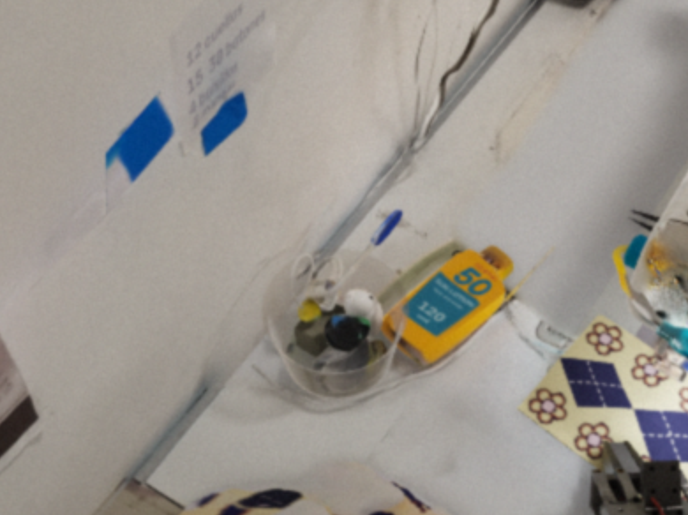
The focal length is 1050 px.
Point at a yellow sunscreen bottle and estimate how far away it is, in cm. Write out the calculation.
Position in the image: (431, 304)
Opposite edges: (430, 275), (476, 329)
Span in the image = √((476 − 430)² + (329 − 275)²) = 71 px
Physical span ≈ 6.5 cm
Depth = focal length × physical span ÷ span in the image = 1050 × 6.5 ÷ 71 = 96.1 cm
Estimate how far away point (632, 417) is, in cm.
92.6
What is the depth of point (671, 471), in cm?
76.1
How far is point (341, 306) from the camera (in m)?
0.938
